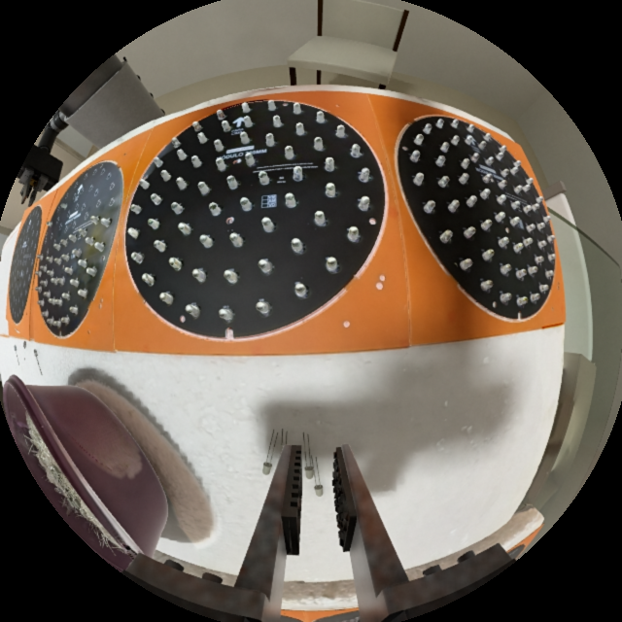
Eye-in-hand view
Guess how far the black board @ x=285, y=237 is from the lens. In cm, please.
11.8
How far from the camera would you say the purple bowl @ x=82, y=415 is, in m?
0.081
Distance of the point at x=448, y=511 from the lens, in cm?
11.3
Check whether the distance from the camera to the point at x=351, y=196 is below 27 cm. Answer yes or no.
yes
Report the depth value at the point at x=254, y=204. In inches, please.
4.7
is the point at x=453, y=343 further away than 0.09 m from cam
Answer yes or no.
yes
